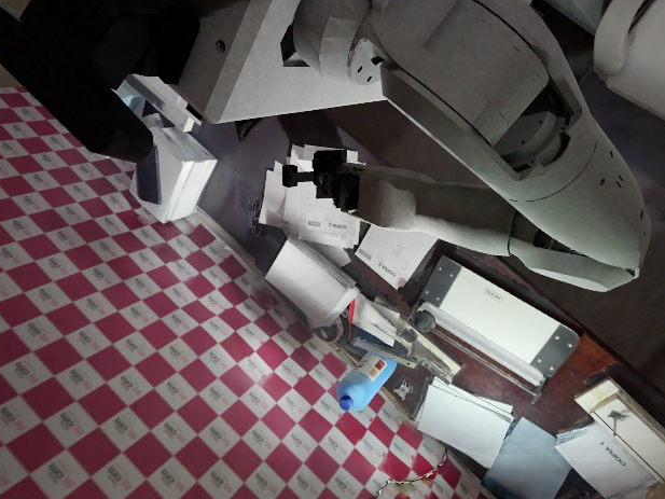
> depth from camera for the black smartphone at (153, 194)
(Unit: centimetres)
approx. 132cm
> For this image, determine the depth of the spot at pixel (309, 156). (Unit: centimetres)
approx. 119cm
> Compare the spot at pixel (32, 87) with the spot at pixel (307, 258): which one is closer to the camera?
the spot at pixel (32, 87)
